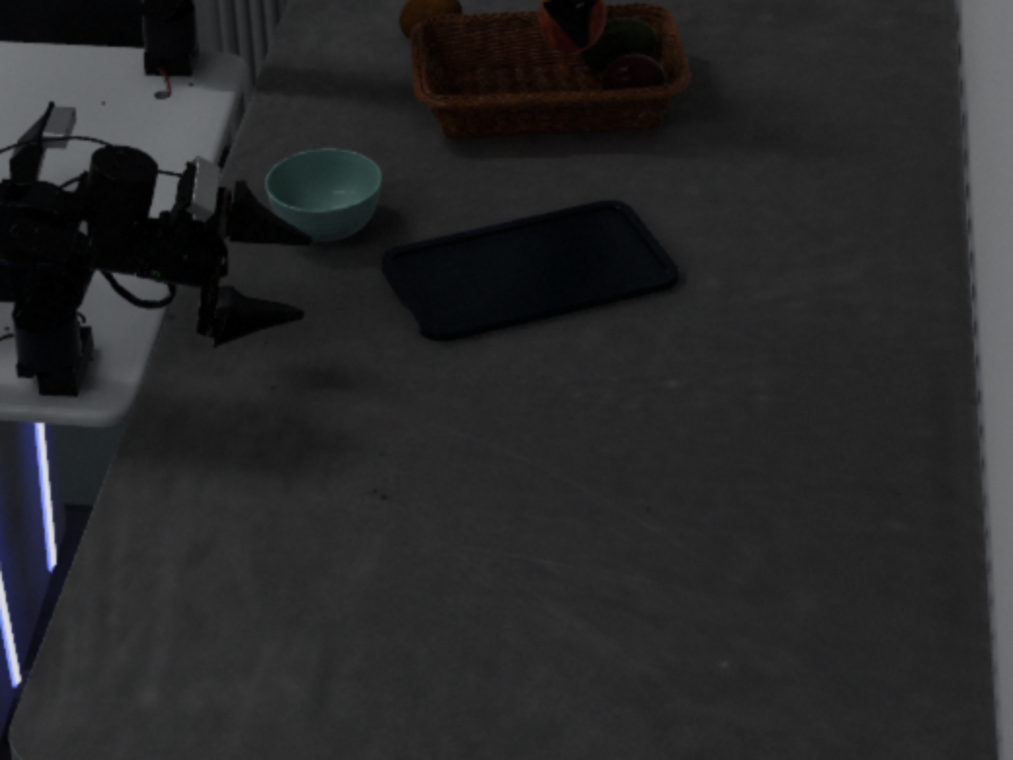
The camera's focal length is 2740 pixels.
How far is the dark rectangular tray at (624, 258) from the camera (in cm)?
282.2
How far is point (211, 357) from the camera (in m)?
2.67
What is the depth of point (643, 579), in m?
2.33
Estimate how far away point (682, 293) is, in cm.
270.2
